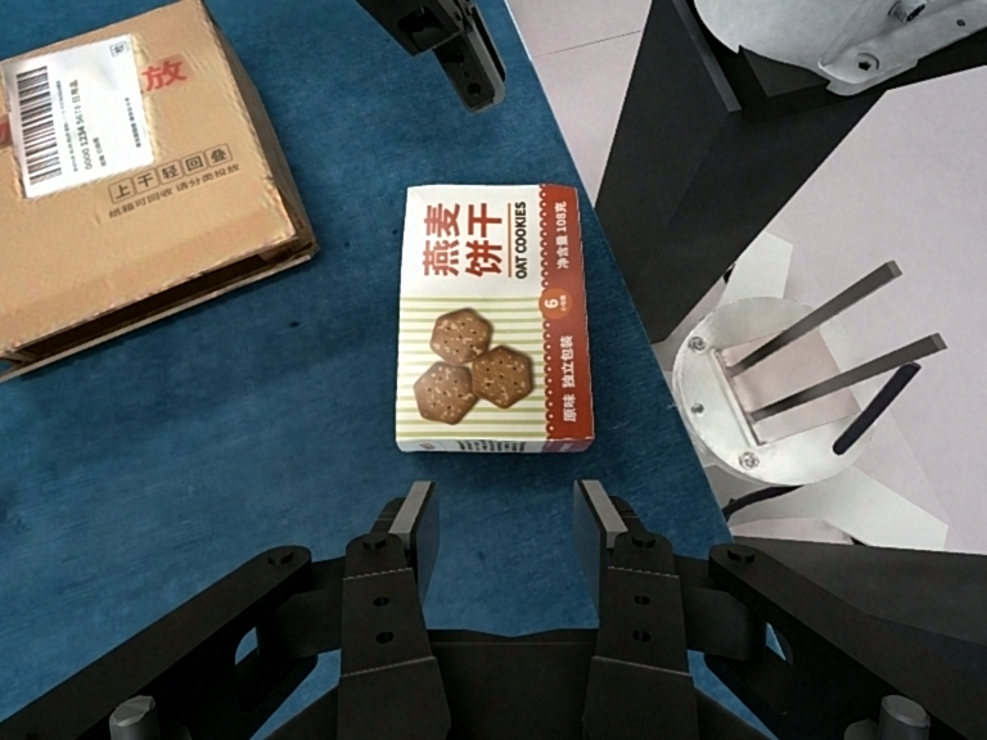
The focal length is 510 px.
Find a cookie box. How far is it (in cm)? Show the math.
Location: (496, 278)
Edge pixels: (494, 186), (494, 451)
Apparent size = 451 - 186 = 265 px
Actual size ≈ 15.2 cm
Distance from the camera = focal length · actual size / apparent size = 510 · 15.2 / 265 = 29.3 cm
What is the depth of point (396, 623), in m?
0.07
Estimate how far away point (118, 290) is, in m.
0.25
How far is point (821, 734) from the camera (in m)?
0.08
